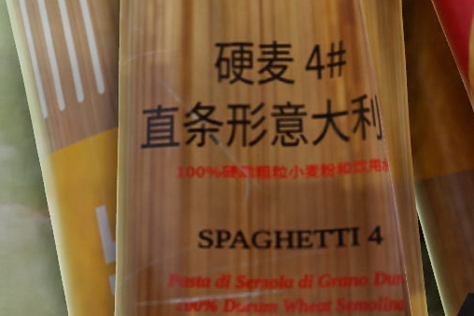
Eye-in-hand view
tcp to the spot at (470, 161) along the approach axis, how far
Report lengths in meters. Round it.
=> About 0.05 meters
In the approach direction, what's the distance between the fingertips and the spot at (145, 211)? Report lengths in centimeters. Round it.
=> About 2 centimeters
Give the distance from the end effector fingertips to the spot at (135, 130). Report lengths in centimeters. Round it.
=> About 4 centimeters
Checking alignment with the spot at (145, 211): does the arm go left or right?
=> Left
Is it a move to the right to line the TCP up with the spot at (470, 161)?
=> Yes
